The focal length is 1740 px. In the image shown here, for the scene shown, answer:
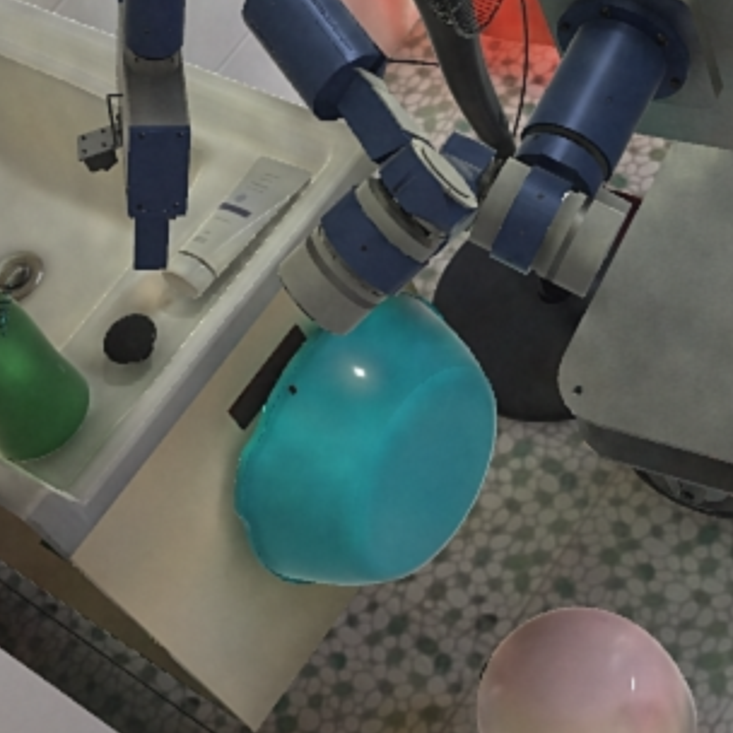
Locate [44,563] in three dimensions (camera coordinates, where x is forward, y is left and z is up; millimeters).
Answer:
(2105, 390, -238)

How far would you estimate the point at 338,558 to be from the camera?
1.712 metres

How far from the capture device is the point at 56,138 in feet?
6.380

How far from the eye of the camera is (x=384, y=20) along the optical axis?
9.459 ft

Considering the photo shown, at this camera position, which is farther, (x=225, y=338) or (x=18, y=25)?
(x=18, y=25)

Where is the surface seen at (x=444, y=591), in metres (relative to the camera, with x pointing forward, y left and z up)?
(2.333, -0.105, -0.303)

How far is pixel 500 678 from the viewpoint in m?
1.888

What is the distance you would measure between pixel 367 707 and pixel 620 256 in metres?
0.685

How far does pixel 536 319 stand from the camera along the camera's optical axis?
2.483 m

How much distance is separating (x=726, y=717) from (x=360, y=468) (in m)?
0.705

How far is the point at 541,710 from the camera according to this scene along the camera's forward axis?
1.849 meters

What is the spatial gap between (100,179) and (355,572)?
532 millimetres

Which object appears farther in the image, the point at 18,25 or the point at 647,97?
the point at 18,25

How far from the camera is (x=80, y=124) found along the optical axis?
6.220 ft

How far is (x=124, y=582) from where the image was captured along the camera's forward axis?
1.635 meters

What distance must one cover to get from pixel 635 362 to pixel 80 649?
969 millimetres
